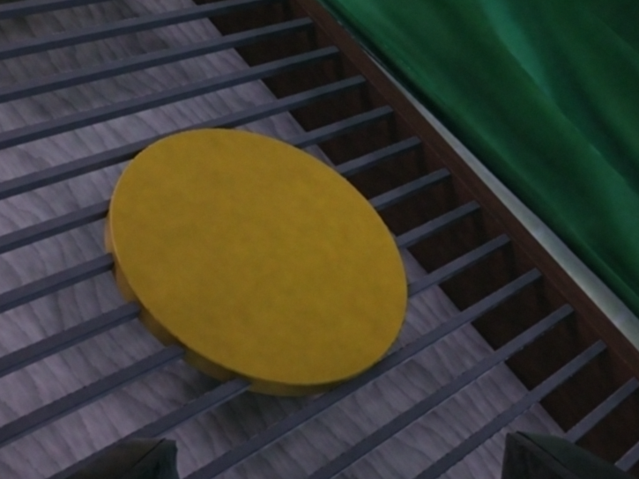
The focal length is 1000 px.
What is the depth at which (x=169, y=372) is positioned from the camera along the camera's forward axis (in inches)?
9.66

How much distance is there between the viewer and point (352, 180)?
31.7cm

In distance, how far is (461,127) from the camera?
0.426 m

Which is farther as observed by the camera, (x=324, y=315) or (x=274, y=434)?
(x=324, y=315)

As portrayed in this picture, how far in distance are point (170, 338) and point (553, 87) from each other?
23.9cm

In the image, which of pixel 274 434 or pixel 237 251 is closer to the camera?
pixel 274 434

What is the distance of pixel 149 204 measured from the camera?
0.755 feet

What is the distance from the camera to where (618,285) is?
399 mm

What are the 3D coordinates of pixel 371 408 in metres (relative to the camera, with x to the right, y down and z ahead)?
(0.014, 0.045, 0.265)

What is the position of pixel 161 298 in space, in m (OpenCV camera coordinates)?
(-0.034, 0.013, 0.215)

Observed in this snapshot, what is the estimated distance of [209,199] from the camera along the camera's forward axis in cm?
23.9

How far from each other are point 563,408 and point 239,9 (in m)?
0.151

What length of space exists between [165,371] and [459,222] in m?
0.100

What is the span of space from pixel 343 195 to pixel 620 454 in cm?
10.7

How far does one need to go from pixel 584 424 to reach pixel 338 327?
0.225ft

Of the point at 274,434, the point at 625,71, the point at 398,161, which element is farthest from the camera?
the point at 625,71

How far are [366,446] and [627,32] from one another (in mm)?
226

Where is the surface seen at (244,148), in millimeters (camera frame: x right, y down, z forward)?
(-19, -23, 256)

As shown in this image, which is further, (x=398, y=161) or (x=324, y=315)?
(x=398, y=161)

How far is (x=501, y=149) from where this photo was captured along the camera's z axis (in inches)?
16.35

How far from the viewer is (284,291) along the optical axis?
0.759 feet

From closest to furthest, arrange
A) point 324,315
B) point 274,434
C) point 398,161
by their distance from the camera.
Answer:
point 274,434, point 324,315, point 398,161

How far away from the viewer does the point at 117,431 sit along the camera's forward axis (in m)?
0.229
